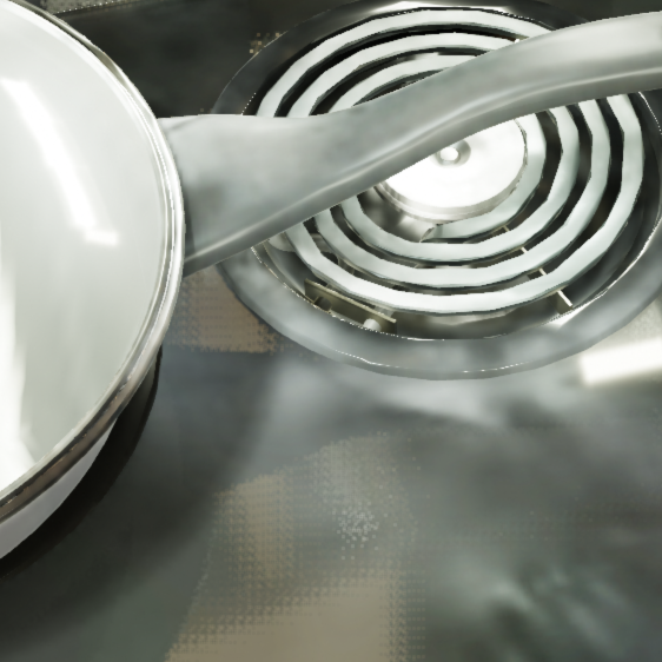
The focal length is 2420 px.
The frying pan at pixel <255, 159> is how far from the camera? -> 80.8 cm
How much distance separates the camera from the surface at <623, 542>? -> 80.4 cm
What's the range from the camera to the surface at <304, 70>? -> 92.1 cm
